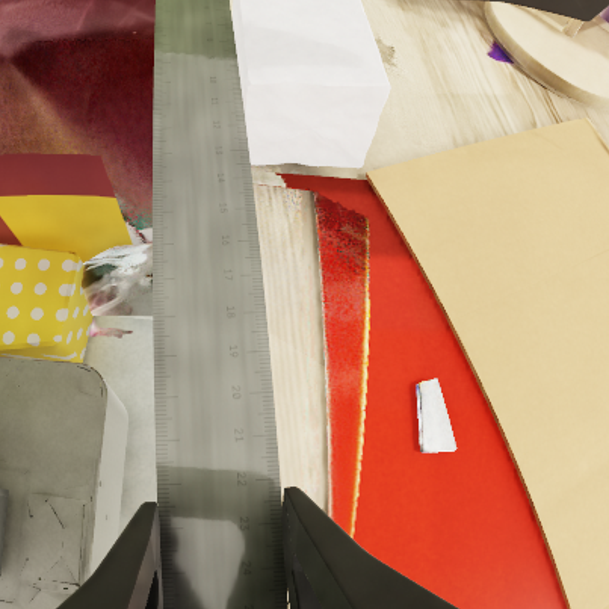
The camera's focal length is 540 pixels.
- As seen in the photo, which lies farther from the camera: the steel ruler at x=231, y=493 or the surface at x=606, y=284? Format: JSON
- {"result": "surface at x=606, y=284"}
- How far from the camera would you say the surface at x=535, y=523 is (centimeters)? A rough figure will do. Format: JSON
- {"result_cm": 19}
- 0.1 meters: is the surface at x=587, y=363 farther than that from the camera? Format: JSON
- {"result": true}
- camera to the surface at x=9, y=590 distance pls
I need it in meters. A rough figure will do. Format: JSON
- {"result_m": 0.55}
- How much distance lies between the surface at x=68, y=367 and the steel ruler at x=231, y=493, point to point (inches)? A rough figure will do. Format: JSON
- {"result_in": 26}
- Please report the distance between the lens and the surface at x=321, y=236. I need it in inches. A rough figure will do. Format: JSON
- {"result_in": 9}
